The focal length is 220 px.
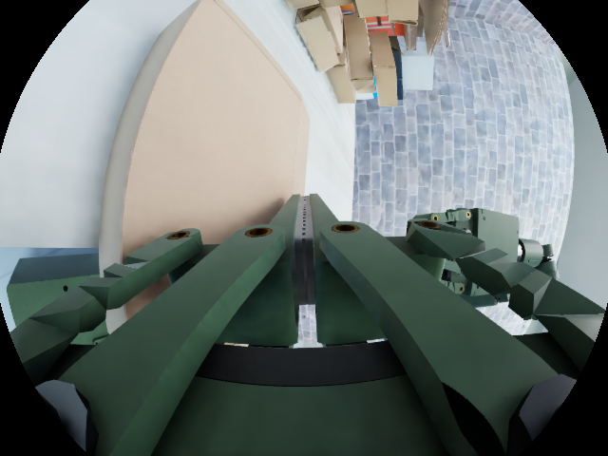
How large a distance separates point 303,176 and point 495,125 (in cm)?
109.4

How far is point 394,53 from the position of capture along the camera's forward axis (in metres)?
0.364

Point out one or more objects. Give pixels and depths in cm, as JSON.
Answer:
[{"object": "cardboard sheet", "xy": [409, 39], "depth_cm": 28.7}, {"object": "cardboard box", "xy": [363, 79], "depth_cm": 30.5}]

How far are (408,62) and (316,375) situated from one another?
0.667m

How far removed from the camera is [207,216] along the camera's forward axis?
0.232 feet

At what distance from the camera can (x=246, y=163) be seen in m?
0.089

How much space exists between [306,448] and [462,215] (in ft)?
0.739

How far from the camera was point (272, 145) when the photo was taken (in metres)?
0.106

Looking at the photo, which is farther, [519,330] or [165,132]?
[519,330]

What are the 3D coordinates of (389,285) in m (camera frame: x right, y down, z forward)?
(0.010, 0.007, 0.023)

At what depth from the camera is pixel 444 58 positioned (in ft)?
2.036

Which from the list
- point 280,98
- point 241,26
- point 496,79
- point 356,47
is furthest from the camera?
point 496,79

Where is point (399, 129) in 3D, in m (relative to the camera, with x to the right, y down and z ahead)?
(0.431, -0.444, 0.839)

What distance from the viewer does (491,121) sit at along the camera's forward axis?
0.636 m

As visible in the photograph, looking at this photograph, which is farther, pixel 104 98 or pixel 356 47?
pixel 356 47

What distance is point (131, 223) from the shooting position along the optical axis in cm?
4.4

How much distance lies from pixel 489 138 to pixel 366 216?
74.5 cm

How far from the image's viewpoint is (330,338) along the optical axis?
0.154 feet
